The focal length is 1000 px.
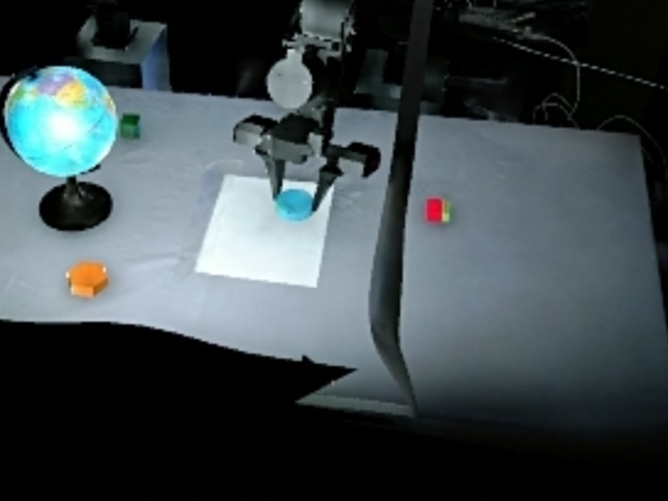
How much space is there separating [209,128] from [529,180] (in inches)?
18.95

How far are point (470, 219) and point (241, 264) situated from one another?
325 millimetres

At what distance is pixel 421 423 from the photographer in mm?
1120

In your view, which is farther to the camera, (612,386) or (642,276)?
(642,276)

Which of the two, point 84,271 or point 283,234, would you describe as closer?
point 84,271

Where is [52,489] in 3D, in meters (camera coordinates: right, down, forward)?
(-0.207, 0.176, 0.719)

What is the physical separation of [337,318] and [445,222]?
0.242 meters

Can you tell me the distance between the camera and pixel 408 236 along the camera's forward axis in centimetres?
135.7

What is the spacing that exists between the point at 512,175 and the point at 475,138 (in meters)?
0.099

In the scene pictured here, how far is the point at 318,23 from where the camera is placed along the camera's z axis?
1.208 metres

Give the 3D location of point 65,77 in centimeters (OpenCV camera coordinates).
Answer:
(-33.4, -21.5, 122.5)

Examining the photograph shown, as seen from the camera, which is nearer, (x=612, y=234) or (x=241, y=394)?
(x=241, y=394)

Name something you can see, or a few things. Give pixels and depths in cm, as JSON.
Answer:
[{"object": "globe", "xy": [74, 124], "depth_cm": 121.2}]

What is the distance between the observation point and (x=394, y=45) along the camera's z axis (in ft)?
5.273

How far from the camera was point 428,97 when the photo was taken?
161.8 centimetres

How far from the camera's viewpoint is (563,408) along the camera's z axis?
1.148m

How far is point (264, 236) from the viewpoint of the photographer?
134.3 centimetres

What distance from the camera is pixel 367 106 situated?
1633mm
